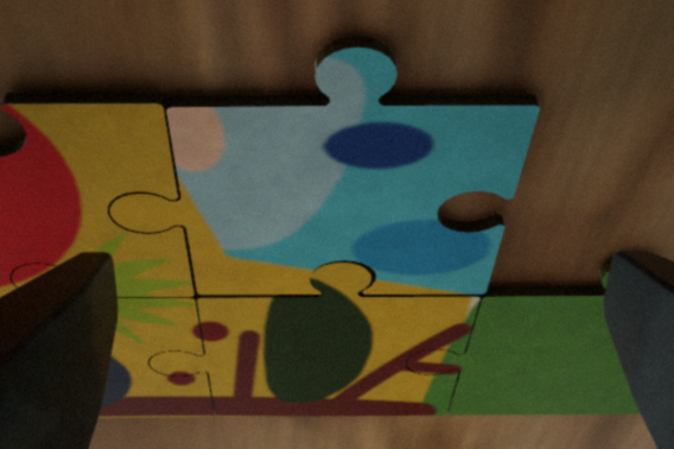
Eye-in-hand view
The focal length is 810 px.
measured fingertip distance to the surface at (x=526, y=238) (inches): 2
lateral correction for the surface at (x=125, y=305): left
the surface at (x=125, y=305) up/down offset (gripper frame) (inches; use signs: + is up): -1
